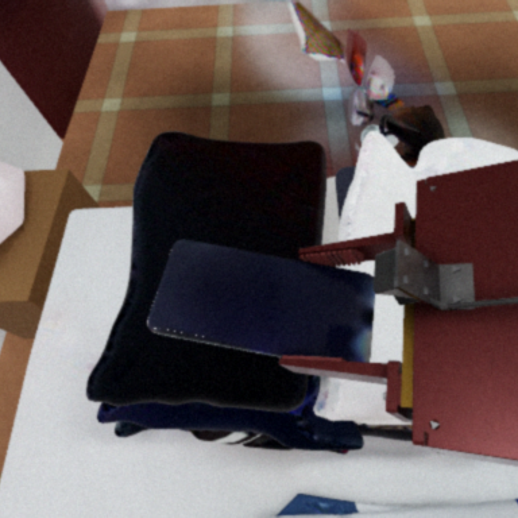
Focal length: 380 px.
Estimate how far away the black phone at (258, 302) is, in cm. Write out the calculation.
Physical size ≈ 15.7 cm
Opposite edges: (159, 284), (373, 324)
Apparent size = sqrt((373 - 159)^2 + (324 - 284)^2) = 218 px
Depth = focal length * physical size / apparent size = 380 * 15.7 / 218 = 27.4 cm
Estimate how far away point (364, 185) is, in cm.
41.9
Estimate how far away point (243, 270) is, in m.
0.281
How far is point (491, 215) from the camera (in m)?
0.213
